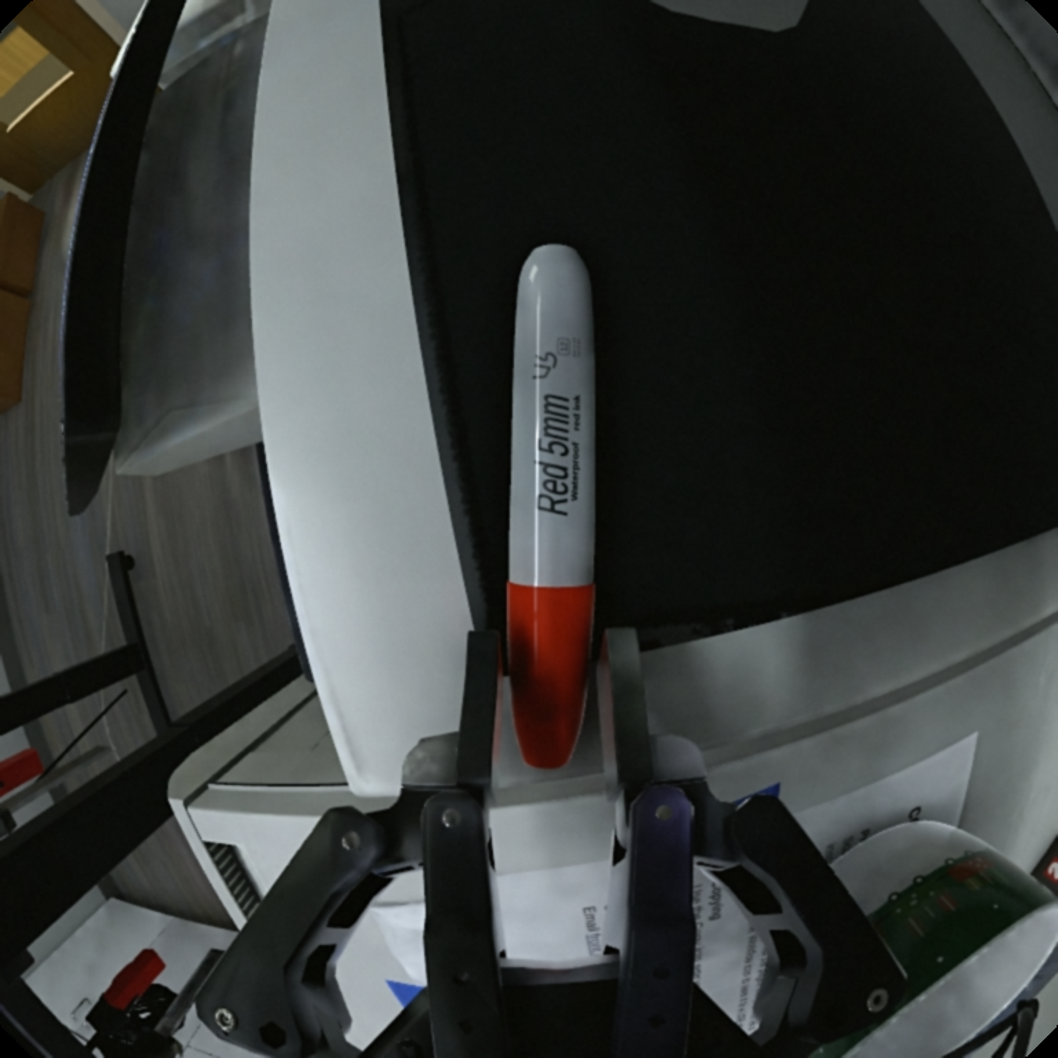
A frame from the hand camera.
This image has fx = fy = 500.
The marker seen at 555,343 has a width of 2.0cm.
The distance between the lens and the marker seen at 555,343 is 11.4cm.
